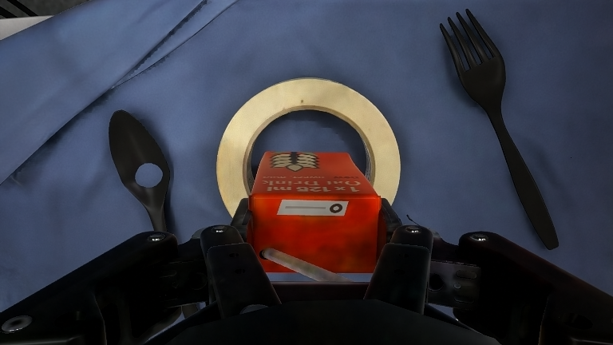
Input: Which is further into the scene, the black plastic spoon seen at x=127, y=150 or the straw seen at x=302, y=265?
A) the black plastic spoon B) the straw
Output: A) the black plastic spoon
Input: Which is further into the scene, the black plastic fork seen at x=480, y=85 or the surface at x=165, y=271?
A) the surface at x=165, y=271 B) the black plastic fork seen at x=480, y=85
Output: B) the black plastic fork seen at x=480, y=85
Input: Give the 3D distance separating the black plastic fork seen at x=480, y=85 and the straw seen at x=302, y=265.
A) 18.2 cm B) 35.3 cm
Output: A) 18.2 cm
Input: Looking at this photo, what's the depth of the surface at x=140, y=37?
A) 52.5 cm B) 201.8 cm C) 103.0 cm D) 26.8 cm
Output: D) 26.8 cm
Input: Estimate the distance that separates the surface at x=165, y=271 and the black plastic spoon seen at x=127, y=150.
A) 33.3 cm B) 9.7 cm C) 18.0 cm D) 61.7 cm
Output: C) 18.0 cm
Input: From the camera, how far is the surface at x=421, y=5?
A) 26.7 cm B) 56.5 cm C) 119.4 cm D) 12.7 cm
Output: A) 26.7 cm
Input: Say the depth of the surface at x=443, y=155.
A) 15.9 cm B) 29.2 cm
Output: B) 29.2 cm
